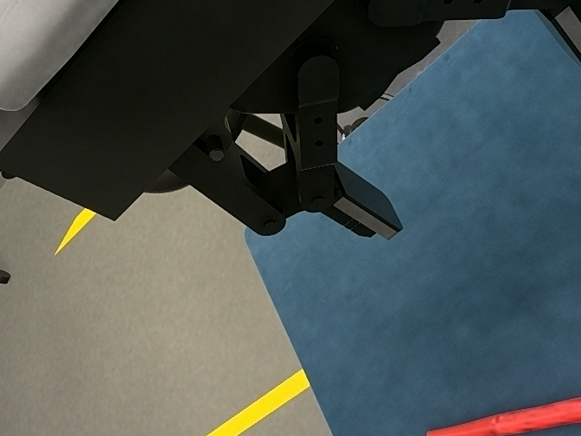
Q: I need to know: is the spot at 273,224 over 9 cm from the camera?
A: Yep.
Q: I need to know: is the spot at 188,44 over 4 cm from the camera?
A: Yep.
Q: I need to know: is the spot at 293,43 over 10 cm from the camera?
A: Yep.
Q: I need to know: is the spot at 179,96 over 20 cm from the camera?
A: Nope.
